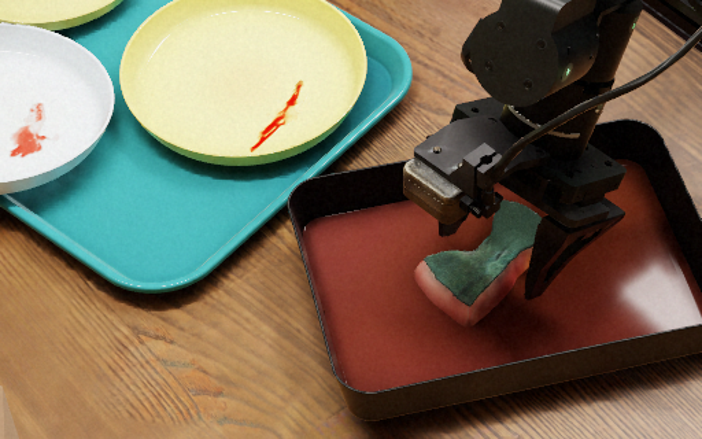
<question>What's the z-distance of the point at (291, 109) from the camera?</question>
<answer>approx. 1.266 m</answer>
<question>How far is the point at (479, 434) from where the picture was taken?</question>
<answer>approx. 1.087 m</answer>
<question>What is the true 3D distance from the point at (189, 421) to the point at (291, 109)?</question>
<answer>approx. 0.277 m</answer>
